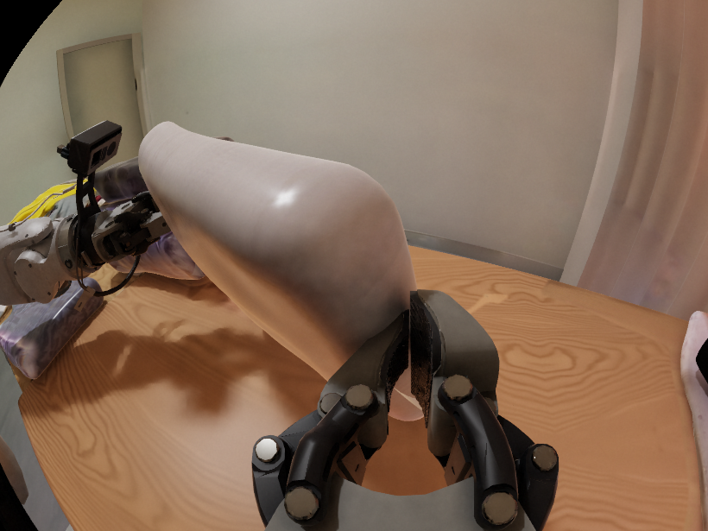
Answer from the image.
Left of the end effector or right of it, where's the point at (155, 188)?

Left.

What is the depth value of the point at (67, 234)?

197 millimeters.

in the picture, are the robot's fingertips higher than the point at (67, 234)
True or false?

False.

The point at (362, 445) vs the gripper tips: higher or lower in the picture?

Lower.

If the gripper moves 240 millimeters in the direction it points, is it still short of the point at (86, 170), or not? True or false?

False.

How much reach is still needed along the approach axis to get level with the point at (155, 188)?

43 millimeters.

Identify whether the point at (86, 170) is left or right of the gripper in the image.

Left.

